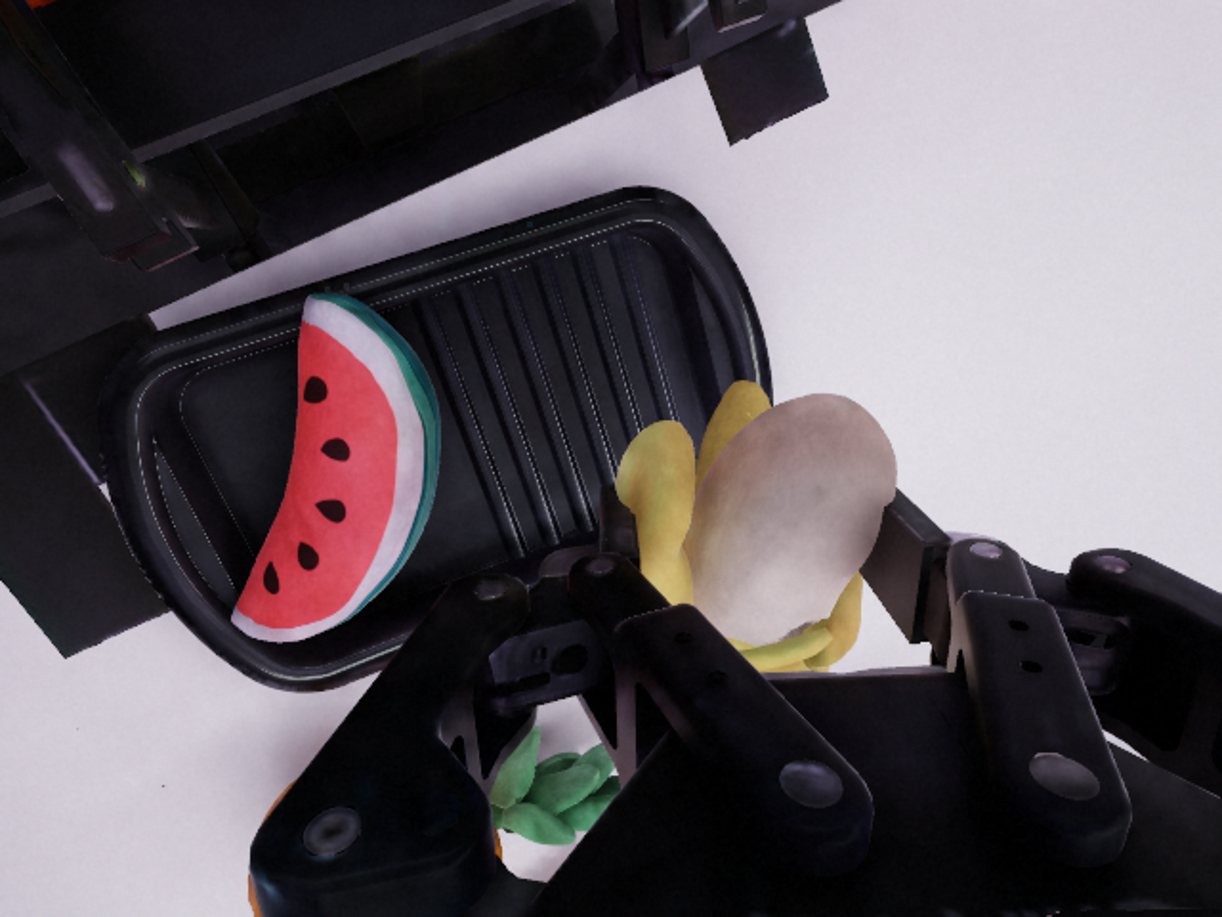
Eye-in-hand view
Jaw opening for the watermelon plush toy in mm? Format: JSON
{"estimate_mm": 53}
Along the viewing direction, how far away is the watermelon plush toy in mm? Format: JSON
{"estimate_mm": 245}
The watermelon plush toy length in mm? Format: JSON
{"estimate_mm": 118}
